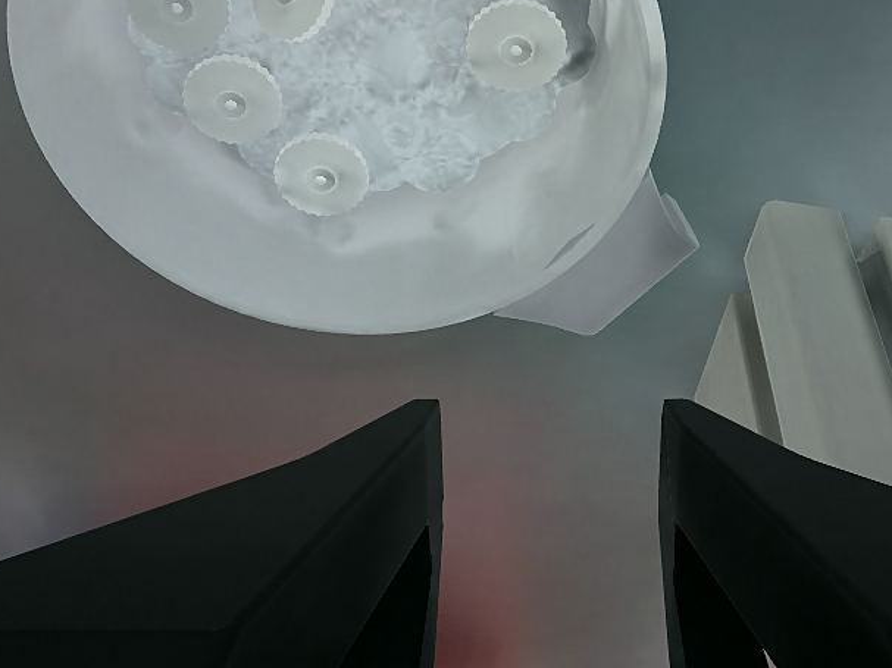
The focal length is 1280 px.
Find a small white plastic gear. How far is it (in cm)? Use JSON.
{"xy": [510, 40], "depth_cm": 20.1}
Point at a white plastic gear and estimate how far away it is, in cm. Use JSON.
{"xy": [221, 107], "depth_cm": 20.8}
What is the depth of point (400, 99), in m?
0.214
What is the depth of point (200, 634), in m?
0.056
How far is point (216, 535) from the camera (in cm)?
7.3
